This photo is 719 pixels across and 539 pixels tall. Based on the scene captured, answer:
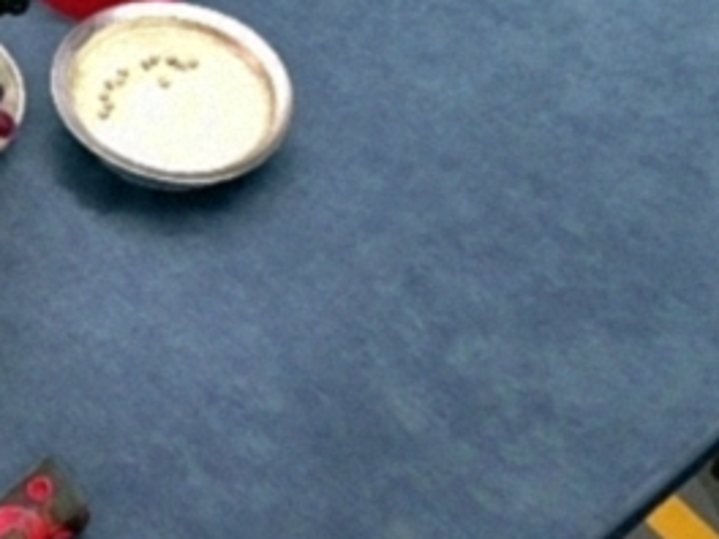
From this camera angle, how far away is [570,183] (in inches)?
39.37

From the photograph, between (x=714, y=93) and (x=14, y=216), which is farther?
(x=714, y=93)

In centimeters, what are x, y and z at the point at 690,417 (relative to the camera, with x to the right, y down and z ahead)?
(17.1, 7.8, 91.0)

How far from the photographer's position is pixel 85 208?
93.1 centimetres

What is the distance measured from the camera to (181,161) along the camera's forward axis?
3.079ft

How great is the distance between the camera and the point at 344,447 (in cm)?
86.3

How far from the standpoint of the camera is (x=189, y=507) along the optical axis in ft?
2.71

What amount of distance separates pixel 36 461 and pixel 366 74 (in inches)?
13.28

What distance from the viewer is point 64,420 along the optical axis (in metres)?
0.84

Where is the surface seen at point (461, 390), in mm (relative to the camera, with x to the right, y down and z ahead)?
(53, 64, 897)

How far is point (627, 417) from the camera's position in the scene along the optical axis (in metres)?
0.90

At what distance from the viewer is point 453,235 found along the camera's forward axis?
0.96 metres

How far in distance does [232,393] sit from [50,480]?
121 mm

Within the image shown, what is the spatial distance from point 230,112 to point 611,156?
0.749ft

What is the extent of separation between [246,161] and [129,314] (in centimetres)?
10.7
